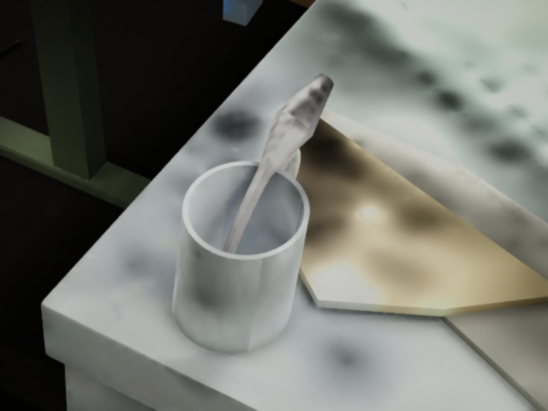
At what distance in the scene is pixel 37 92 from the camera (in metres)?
2.357

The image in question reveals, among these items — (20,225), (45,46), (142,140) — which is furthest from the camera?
(142,140)

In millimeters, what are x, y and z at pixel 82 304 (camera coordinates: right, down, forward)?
(-110, 57, 777)

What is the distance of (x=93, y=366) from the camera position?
79.1 centimetres

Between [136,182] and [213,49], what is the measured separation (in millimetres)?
396

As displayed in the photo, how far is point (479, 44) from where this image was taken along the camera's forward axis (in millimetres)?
969

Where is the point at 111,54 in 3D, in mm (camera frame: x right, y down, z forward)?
(-292, -272, 2434)

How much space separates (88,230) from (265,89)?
1.265 metres

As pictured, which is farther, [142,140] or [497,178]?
[142,140]

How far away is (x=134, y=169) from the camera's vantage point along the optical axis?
2.240 m

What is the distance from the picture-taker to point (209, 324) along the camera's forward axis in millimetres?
746

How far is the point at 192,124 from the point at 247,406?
63.09 inches

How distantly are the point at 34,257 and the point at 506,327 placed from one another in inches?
55.47

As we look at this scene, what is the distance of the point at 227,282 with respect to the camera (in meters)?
0.717

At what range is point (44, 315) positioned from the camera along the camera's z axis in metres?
0.780

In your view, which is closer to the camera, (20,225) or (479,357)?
(479,357)

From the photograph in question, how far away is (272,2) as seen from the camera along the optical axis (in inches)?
100.67
